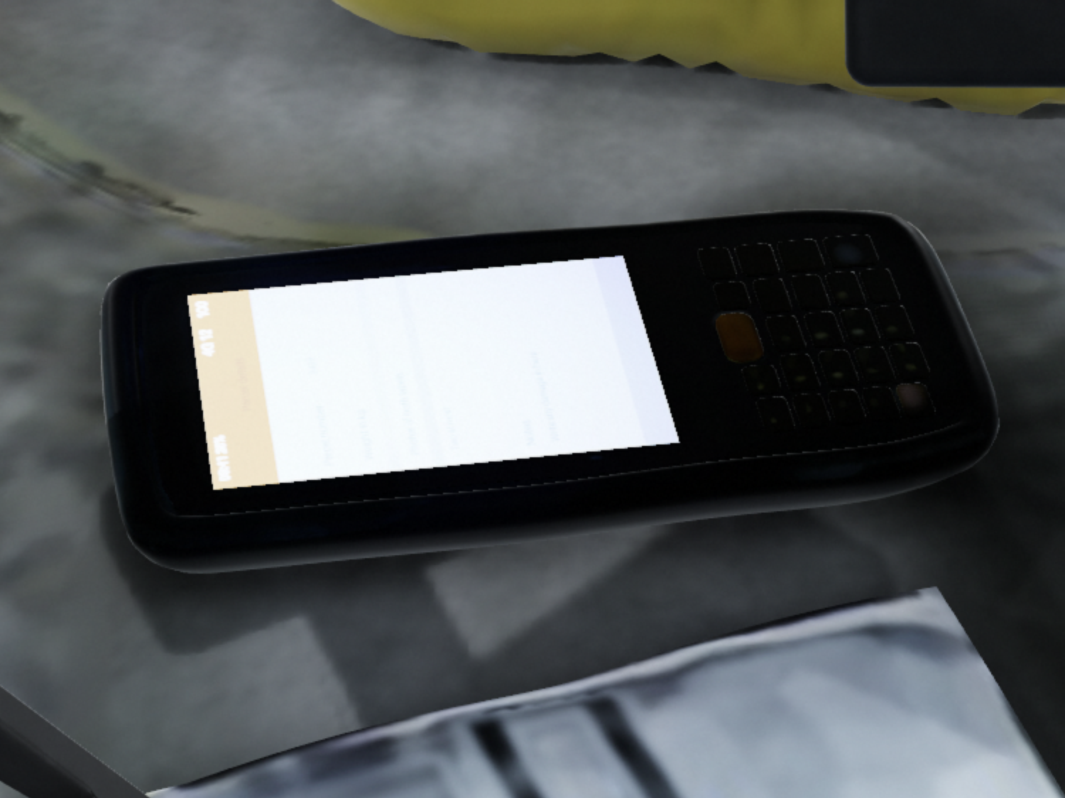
Could you tell me how long the black handheld scanner @ x=509, y=382 is in the real world?
Options: 30.2 cm | 16.7 cm
16.7 cm

